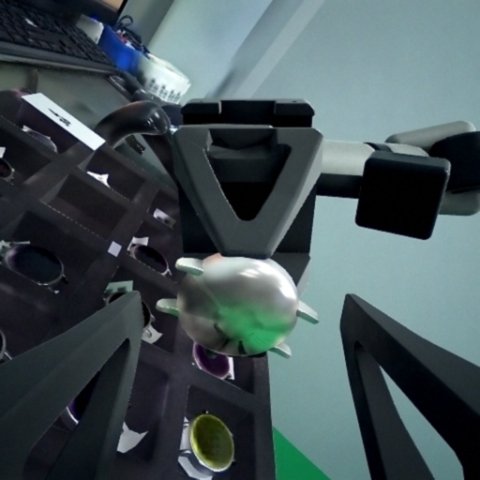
| left/right shift for the white card at (42,103) | Left by 207 millimeters. |
| left/right shift for the spot at pixel (288,112) | Right by 22 millimeters. |
| left/right shift for the spot at pixel (126,267) | Left by 94 millimeters. |
